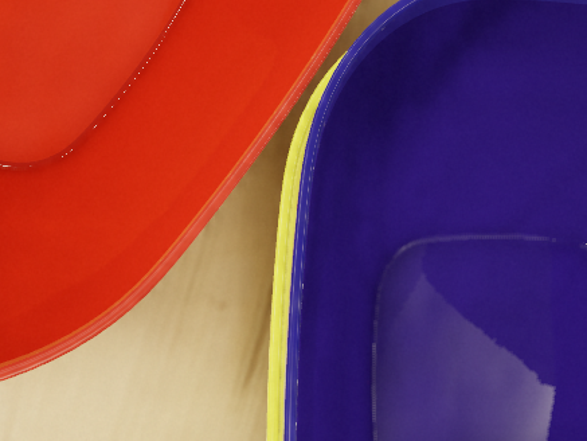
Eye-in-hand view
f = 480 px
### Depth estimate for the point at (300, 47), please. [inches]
~4.3 inches

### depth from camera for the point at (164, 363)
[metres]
~0.156 metres

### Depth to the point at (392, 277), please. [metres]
~0.165 metres

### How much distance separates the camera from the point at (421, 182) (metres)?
~0.147 metres

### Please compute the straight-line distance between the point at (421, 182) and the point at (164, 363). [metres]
~0.100 metres

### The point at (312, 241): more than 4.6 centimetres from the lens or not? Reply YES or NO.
YES

